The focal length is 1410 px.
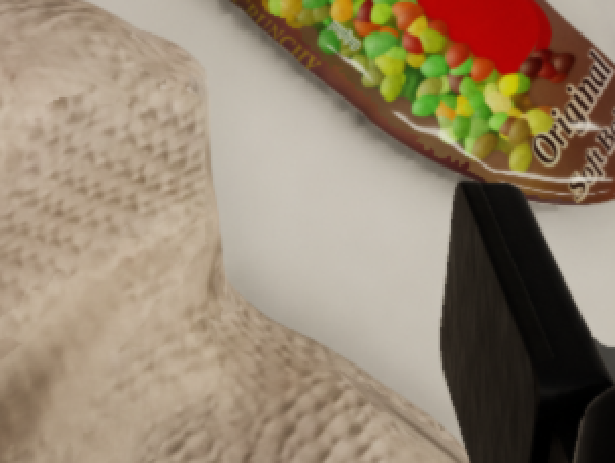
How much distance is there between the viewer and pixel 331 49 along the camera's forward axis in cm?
31.7

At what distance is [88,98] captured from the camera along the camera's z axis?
234 millimetres

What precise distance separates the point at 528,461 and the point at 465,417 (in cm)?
2.5

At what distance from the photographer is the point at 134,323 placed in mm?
255

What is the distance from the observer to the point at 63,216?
0.243 m

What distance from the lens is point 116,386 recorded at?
0.251 m

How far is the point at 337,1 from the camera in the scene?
0.319 m

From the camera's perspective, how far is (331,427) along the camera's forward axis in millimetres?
266

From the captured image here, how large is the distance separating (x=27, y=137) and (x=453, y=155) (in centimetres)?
12.1

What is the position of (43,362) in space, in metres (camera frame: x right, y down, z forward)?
(-0.046, 0.023, 0.245)

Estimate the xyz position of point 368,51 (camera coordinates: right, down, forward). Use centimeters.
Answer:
(1.4, -4.0, 31.8)

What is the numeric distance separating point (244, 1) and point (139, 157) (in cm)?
8.2

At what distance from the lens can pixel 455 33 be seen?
1.066 ft

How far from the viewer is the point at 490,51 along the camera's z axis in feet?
1.071

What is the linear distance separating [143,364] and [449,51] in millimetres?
112

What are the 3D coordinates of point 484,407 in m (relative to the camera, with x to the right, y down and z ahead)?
(0.016, 0.016, 0.129)
